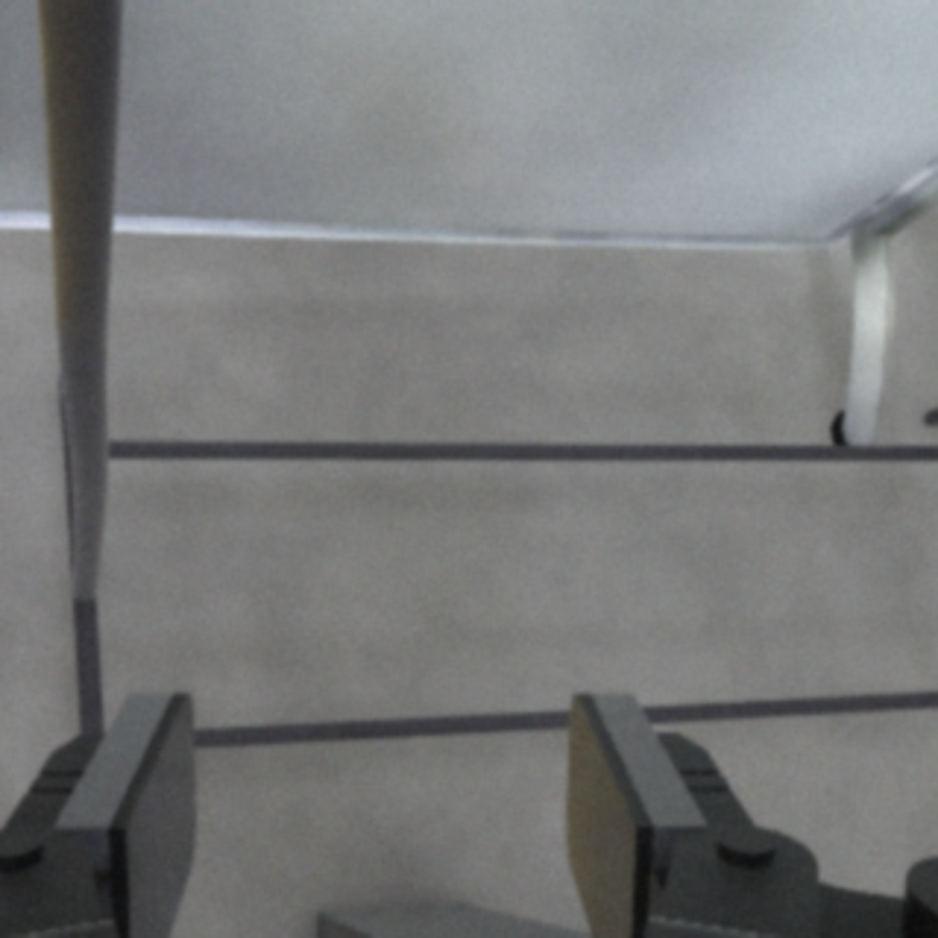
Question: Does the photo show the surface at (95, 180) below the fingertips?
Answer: No.

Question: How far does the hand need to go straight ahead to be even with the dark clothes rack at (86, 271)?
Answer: Something like 287 mm.

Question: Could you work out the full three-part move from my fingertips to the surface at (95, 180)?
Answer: Approximately 80 mm left, 75 mm up and 230 mm forward.

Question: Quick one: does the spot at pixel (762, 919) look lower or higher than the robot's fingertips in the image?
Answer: In the image, the spot at pixel (762, 919) appears lower than the robot's fingertips.

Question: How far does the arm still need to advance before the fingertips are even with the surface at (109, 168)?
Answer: 231 mm more.

